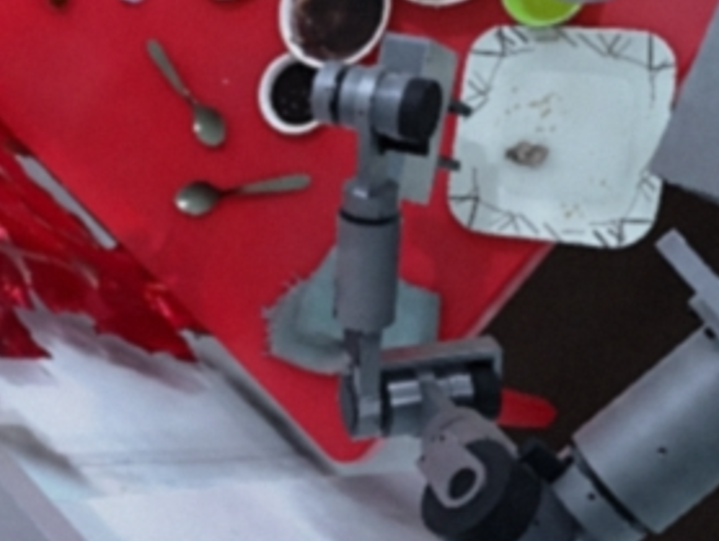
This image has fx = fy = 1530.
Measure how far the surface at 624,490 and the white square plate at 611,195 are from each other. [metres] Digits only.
0.56
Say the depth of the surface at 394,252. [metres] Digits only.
1.26
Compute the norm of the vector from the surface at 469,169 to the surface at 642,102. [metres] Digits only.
0.18
